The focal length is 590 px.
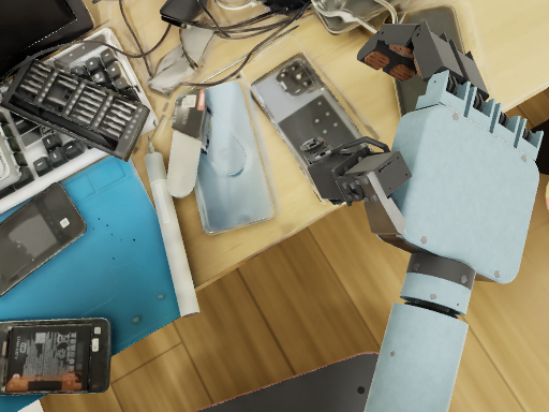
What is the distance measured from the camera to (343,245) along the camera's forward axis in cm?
135.9

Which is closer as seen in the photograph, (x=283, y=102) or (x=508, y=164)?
(x=508, y=164)

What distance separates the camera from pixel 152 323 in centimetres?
60.7

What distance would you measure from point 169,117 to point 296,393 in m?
0.580

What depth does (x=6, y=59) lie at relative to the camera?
0.665 m

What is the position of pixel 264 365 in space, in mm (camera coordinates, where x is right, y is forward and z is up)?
(-23, 1315, -355)

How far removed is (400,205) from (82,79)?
42.9 cm

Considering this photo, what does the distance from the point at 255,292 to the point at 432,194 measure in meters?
1.030

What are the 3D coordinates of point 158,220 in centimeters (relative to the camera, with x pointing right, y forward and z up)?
(-12.5, 63.5, -1.6)

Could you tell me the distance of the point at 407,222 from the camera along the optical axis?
13.77 inches

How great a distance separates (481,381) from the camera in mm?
1245

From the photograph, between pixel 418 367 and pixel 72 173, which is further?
pixel 72 173

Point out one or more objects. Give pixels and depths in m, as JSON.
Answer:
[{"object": "grey crumpled sheet", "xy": [173, 64], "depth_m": 0.667}, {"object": "black screwdriver bit tray", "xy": [64, 118], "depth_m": 0.647}, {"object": "light blue phone back cover", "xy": [218, 186], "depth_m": 0.631}, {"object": "open black phone", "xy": [63, 356], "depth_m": 0.600}]

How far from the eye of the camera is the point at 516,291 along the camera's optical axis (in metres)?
1.282

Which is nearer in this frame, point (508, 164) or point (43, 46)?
point (508, 164)

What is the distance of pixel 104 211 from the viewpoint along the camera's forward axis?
0.646 metres

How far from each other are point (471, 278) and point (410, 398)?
83 millimetres

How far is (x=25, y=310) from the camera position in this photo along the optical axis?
0.629 metres
